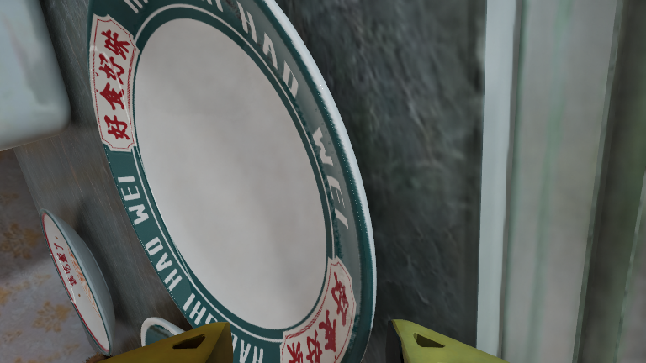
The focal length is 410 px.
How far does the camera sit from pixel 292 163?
13.2 cm

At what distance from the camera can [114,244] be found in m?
0.37

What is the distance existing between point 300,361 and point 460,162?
0.331 feet

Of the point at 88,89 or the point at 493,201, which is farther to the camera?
the point at 88,89

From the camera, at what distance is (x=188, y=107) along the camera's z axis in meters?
0.17

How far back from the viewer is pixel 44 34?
285 millimetres

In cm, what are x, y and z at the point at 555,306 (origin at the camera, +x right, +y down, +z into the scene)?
(6.5, 3.5, 11.5)

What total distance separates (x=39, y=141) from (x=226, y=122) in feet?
1.32

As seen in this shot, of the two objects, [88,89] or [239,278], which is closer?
[239,278]

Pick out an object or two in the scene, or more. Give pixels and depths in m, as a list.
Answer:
- white plate (80,271): 0.492 m

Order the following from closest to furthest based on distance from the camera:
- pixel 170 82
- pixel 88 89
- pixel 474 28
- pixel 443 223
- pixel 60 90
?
pixel 474 28
pixel 443 223
pixel 170 82
pixel 88 89
pixel 60 90

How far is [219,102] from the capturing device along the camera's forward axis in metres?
0.15

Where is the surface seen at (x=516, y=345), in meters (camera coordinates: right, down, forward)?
(0.060, 0.051, 0.128)

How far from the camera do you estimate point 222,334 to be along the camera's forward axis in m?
0.09

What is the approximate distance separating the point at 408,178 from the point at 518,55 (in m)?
0.04

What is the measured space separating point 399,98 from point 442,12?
2.3 cm

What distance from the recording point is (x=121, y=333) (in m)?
0.48

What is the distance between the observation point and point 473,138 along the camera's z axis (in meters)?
0.10
